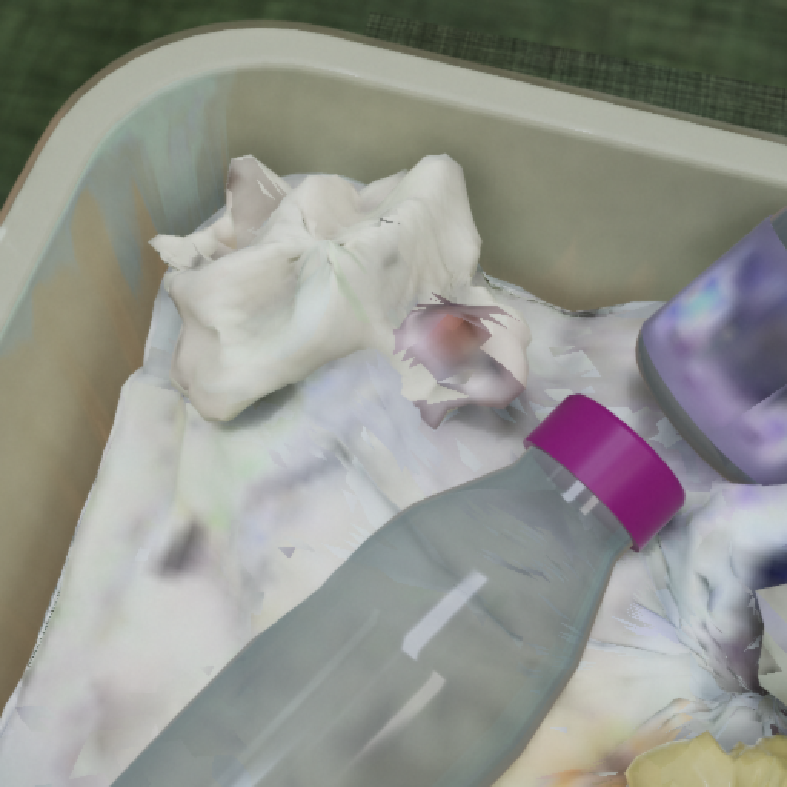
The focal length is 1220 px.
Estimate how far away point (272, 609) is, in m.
0.26
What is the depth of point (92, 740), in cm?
26.4
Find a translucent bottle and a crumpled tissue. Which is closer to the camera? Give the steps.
Translucent bottle: pixel (425, 657), depth ≈ 23.6 cm
Crumpled tissue: pixel (363, 254), depth ≈ 26.6 cm
Comparison: 23.6 < 26.6
Closer: translucent bottle
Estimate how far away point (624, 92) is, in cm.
75.7
